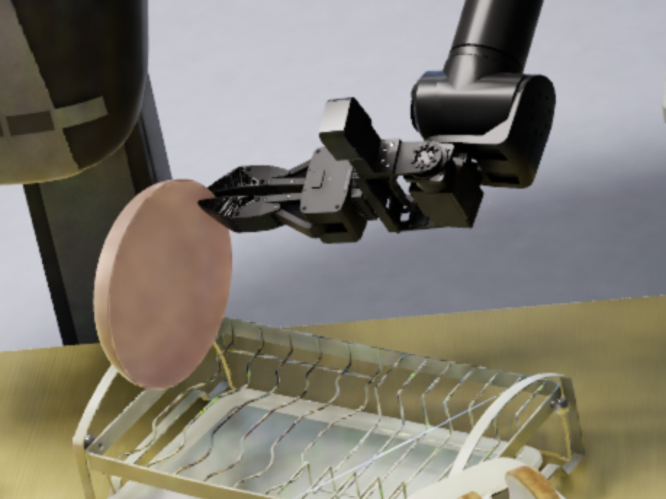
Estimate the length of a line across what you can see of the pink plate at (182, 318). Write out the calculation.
Real size: about 20.6 cm
Opposite edges: (163, 181), (163, 389)
Size in pixels = 389 - 181 = 208 px
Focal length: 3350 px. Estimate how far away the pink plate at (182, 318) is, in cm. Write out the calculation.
Depth = focal length * real size / size in pixels = 3350 * 20.6 / 208 = 331.8 cm
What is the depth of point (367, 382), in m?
3.446
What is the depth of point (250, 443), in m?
3.381
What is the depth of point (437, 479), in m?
3.269
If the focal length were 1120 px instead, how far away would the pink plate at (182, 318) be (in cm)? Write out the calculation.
Depth = focal length * real size / size in pixels = 1120 * 20.6 / 208 = 110.9 cm
